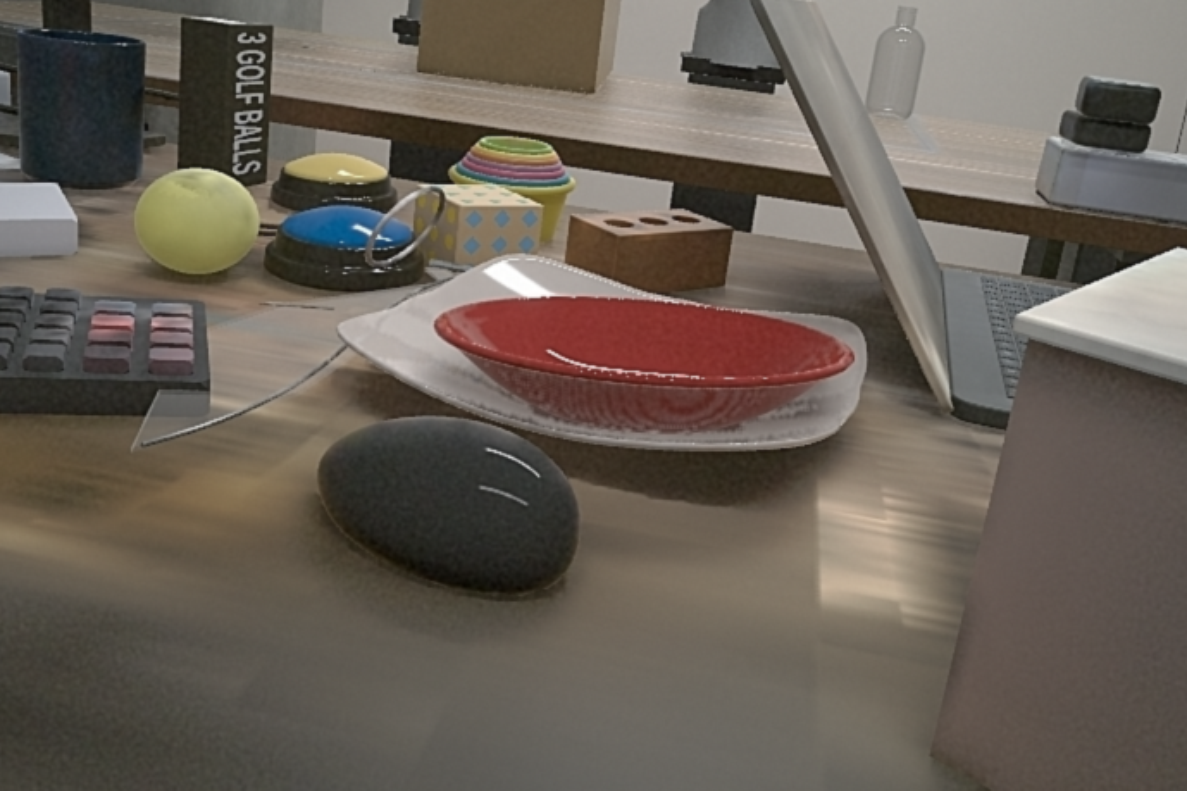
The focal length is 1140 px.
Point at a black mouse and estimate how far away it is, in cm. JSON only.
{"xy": [515, 538], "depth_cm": 32.9}
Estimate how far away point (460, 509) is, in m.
0.33
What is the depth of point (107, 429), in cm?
41.7
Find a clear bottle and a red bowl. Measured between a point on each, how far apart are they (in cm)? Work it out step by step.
Clear bottle: at (900, 57), depth ≈ 140.8 cm
Red bowl: at (610, 345), depth ≈ 52.9 cm
Difference across the image ≈ 50.2 cm
Depth difference = 140.8 - 52.9 = 87.9 cm
Total distance = √(difference across the image² + depth difference²) = √(50.2² + 87.9²) = 101.2 cm
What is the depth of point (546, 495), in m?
0.34
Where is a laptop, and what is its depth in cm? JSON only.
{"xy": [960, 312], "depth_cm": 69.2}
